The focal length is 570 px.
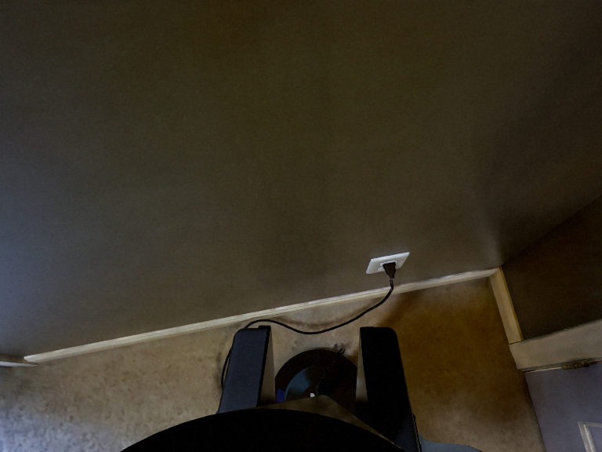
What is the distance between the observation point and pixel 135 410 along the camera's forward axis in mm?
1309

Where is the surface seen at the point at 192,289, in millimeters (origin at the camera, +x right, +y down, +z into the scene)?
(-182, 107, 959)

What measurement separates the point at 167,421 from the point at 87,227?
845 millimetres

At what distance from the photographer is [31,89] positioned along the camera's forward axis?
13.59 inches

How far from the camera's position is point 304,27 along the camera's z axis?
13.23 inches

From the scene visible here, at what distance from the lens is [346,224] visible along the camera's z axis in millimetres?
752

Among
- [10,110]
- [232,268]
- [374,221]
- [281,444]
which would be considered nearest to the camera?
[281,444]

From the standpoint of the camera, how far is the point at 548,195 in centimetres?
80.1

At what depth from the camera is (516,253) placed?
1.214 metres

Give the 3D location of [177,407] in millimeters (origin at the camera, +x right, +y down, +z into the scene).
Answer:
(-282, 415, 1308)

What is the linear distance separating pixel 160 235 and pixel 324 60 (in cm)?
35.4

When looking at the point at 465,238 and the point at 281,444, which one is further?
the point at 465,238

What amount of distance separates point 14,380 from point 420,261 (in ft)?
3.182

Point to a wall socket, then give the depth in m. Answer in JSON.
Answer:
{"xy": [373, 264], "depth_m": 1.017}

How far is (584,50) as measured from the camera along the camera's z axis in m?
0.423

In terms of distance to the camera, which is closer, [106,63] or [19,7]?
[19,7]

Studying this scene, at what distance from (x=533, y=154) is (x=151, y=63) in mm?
449

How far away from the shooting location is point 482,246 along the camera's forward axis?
3.514ft
